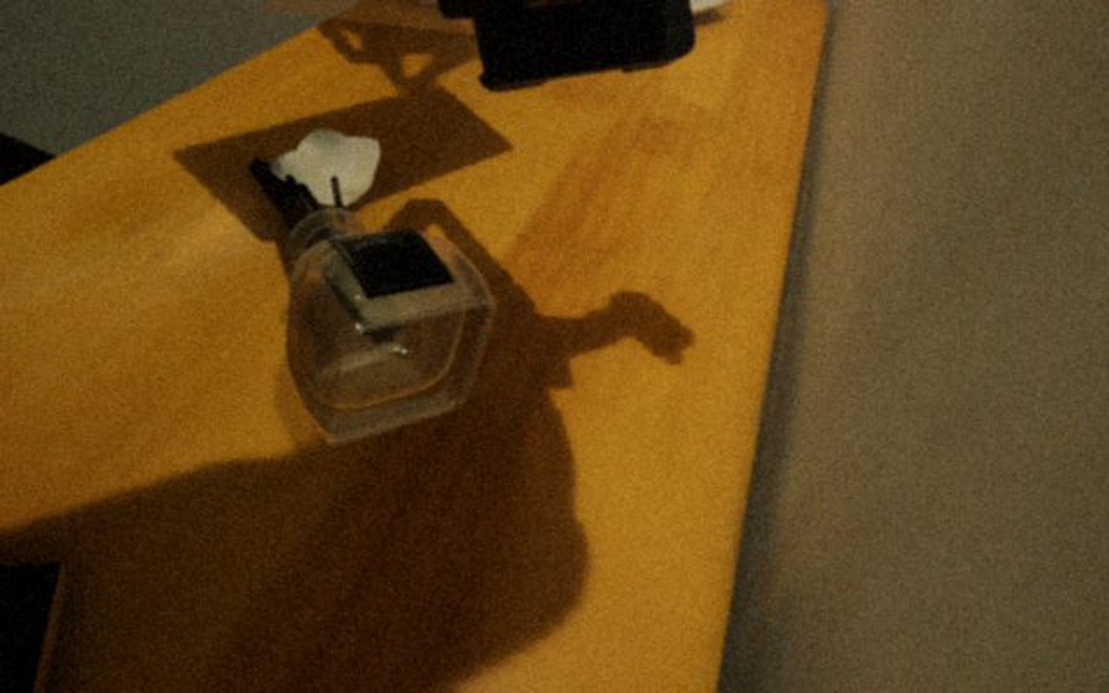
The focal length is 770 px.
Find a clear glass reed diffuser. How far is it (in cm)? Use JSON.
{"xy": [375, 323], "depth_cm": 21.7}
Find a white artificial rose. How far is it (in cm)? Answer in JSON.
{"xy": [349, 170], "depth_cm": 32.7}
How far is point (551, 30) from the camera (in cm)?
21.4
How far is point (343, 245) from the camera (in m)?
0.235
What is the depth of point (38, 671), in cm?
17.3
